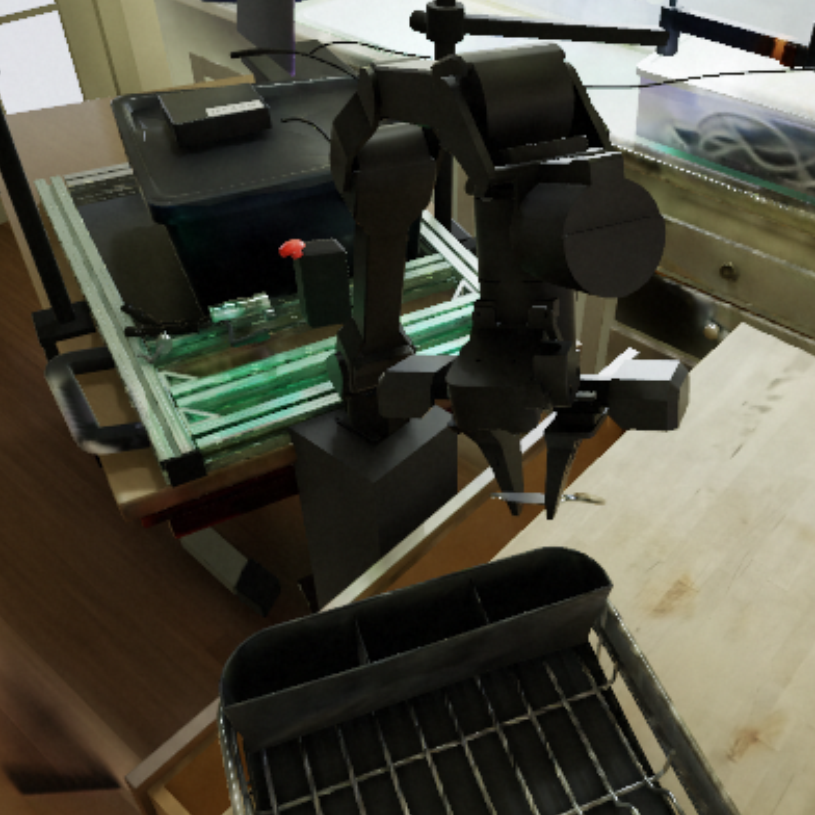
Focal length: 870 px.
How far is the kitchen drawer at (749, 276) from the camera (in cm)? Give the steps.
Real size ~ 10.5 cm
Edges: (740, 301), (760, 251)
Size in pixels = sqrt((760 - 740)**2 + (301 - 251)**2) = 54 px
Depth = focal length * real size / size in pixels = 870 * 10.5 / 54 = 169.2 cm
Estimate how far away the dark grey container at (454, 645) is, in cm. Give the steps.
Real size ~ 31.1 cm
Edges: (220, 703), (606, 575)
Size in pixels = sqrt((606 - 220)**2 + (703 - 575)**2) = 407 px
Depth = focal length * real size / size in pixels = 870 * 31.1 / 407 = 66.5 cm
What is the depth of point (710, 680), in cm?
80.7
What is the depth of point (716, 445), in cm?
103.9
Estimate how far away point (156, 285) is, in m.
1.24
